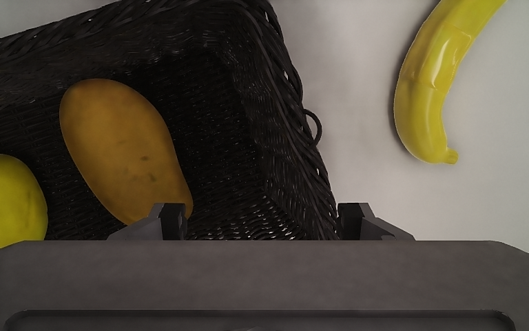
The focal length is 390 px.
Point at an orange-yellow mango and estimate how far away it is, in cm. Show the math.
Pixel: (106, 114)
Edge pixels: (78, 169), (171, 137)
Span in pixels = √((171 − 78)² + (169 − 137)²) = 98 px
True span ≈ 6.2 cm
Depth = focal length × true span / span in pixels = 390 × 6.2 / 98 = 24.7 cm
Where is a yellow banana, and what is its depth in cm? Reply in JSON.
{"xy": [418, 69], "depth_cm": 28.6}
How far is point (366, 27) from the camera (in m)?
0.302
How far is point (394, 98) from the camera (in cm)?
31.0
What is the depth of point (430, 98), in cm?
28.6
